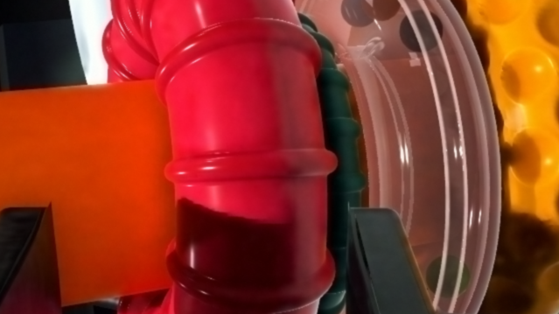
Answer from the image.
depth from camera for point (x=35, y=103)
Measure in inches. Return JSON. -> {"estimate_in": 6.5}
Guess how far the pink ring at (x=259, y=182) is from the lens. Measure in inches. Return JSON. -> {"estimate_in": 5.7}
Tell me the distance between point (x=147, y=136) and the pink ring at (x=259, y=182). Measure in inches. Return JSON. -> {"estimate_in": 1.2}
what depth is point (x=24, y=111) at
Measure in inches. Return JSON. -> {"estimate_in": 6.4}
depth of point (x=506, y=36)
Measure in inches. Return JSON. -> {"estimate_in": 6.7}
Need depth of point (x=228, y=24) from the camera. Measure in inches. Return JSON. -> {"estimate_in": 5.8}
Kindly provide the distance between point (x=35, y=103) and point (x=157, y=139). Measure in inches. Return JSON. -> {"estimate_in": 0.8}
